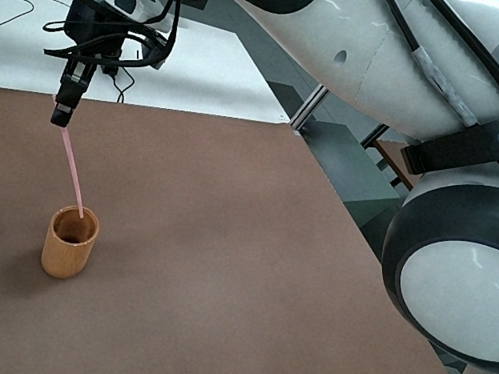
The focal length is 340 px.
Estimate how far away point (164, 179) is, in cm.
92.7
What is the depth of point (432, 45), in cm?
20.2
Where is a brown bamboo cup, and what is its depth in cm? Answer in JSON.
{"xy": [79, 233], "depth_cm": 66.9}
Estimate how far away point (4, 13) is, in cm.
109.2
